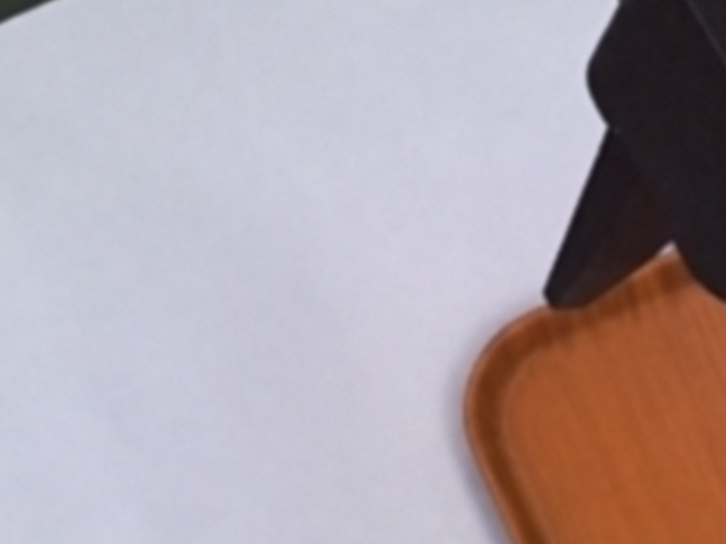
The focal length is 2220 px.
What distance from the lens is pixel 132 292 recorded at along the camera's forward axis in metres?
0.693

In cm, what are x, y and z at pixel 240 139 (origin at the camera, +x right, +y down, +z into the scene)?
(-3.9, -4.2, 70.9)

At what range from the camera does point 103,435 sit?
676 mm

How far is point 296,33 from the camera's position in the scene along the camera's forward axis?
72.1cm

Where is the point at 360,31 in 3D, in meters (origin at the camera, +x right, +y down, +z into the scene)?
(-0.001, -0.077, 0.718)

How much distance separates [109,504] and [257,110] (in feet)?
0.445

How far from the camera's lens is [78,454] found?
0.675 metres

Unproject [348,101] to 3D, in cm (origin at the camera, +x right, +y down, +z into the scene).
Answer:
(-0.4, -5.4, 70.9)

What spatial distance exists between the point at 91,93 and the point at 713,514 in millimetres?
243

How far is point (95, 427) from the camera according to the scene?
2.222 feet

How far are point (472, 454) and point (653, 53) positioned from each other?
0.372 metres

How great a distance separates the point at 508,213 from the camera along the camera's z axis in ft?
2.250

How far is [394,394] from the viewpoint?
0.668 m

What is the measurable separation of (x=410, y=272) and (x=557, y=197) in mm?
51

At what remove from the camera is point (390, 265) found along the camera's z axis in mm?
685

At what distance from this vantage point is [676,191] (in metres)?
0.298
